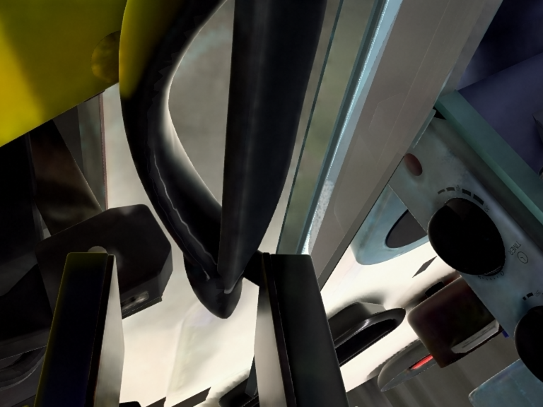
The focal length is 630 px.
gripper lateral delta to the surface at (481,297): Right 0.131 m
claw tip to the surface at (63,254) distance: 0.105 m
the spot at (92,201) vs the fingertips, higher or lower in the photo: Higher
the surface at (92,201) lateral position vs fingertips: Left 0.033 m
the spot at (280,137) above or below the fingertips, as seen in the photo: Above
